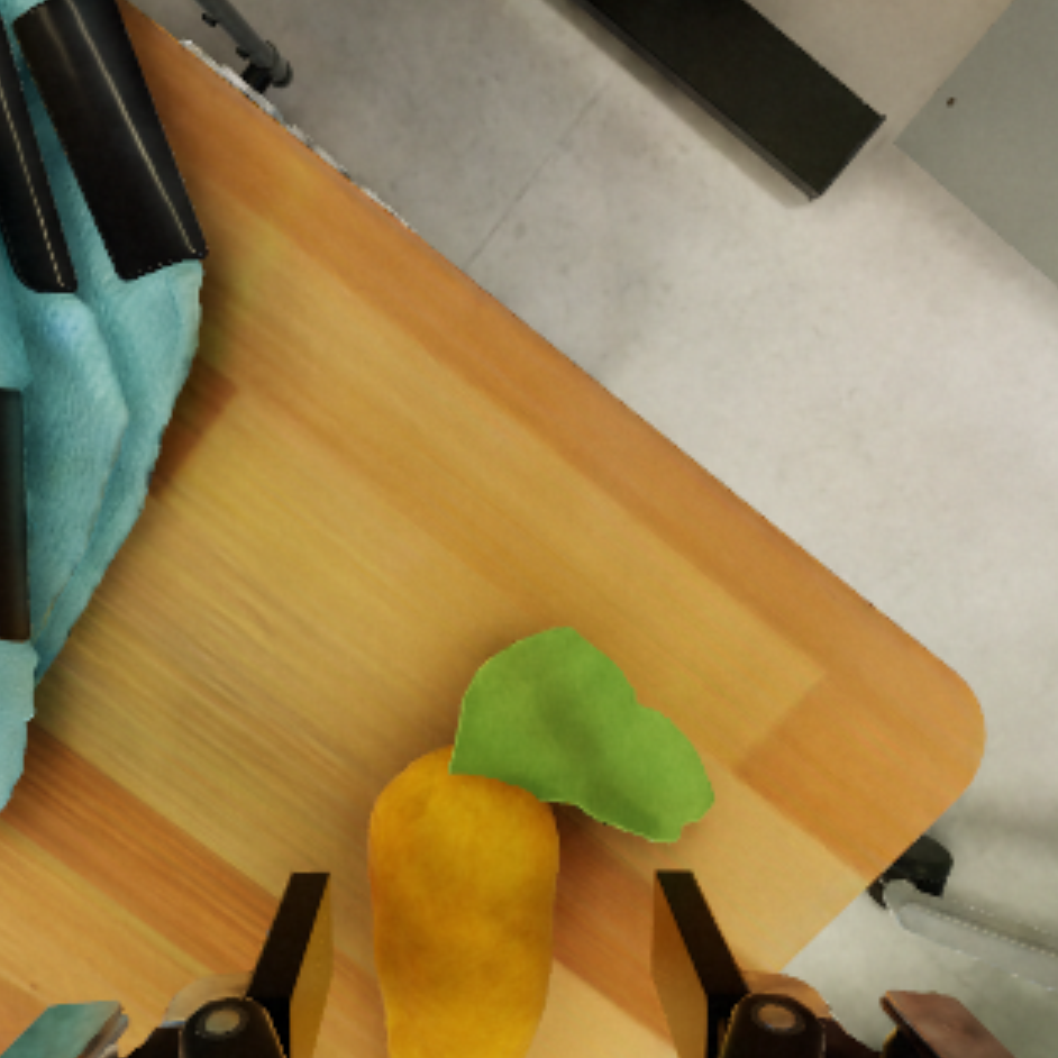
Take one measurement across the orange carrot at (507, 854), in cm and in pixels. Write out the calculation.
Actual span ≈ 8.6 cm
Edge pixels: (387, 1030), (627, 681)
Span in pixels = √((627 - 387)² + (1030 - 681)²) = 424 px
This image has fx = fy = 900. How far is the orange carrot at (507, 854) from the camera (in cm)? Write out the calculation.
Depth = focal length · actual span / span in pixels = 900 · 8.6 / 424 = 18.3 cm
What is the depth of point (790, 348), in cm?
72.7
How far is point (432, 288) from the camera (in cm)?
17.8
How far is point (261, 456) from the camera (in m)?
0.187
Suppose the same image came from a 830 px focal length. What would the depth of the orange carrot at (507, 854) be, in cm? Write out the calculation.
Depth = focal length · actual span / span in pixels = 830 · 8.6 / 424 = 16.8 cm
